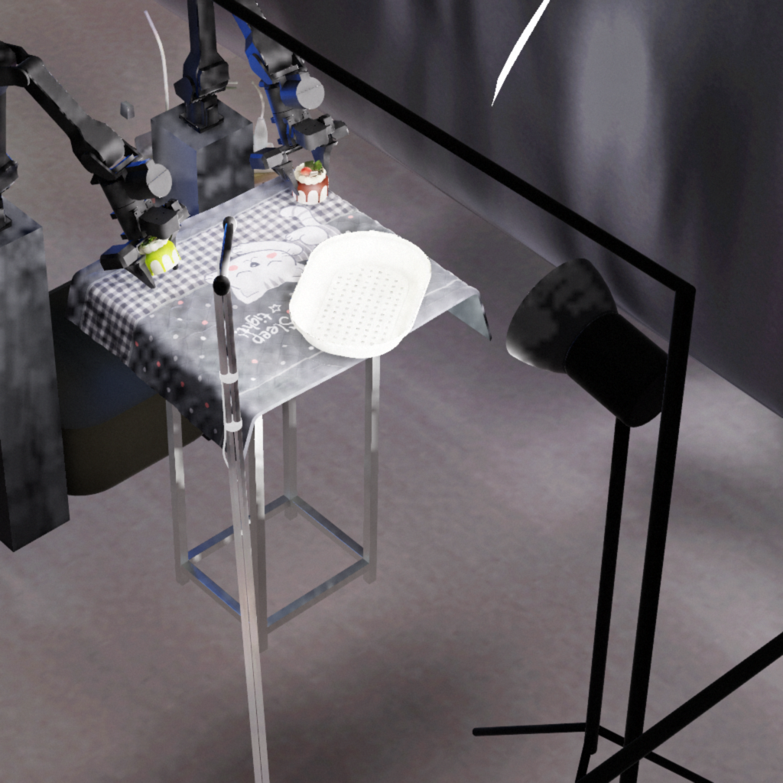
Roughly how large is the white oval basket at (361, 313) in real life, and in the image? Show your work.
Real size ≈ 22.5 cm
Opposite edges: (302, 271), (417, 314)
Size in pixels = √((417 - 302)² + (314 - 271)²) = 123 px
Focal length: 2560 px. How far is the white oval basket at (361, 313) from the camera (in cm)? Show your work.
Distance from the camera = focal length · real size / size in pixels = 2560 · 22.5 / 123 = 468.3 cm
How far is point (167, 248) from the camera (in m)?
4.429
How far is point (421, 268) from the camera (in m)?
4.535
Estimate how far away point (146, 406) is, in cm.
511.9
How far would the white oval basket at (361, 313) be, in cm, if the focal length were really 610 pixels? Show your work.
Distance from the camera = focal length · real size / size in pixels = 610 · 22.5 / 123 = 111.6 cm
